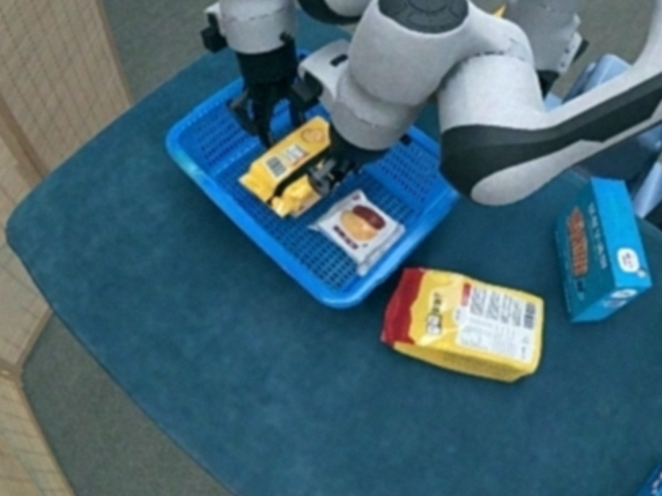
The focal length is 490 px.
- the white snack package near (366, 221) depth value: 66.6 cm
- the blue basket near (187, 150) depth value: 66.4 cm
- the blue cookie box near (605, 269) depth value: 54.6 cm
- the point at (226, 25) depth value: 51.0 cm
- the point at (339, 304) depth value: 54.2 cm
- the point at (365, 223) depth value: 66.5 cm
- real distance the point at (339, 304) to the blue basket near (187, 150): 31.0 cm
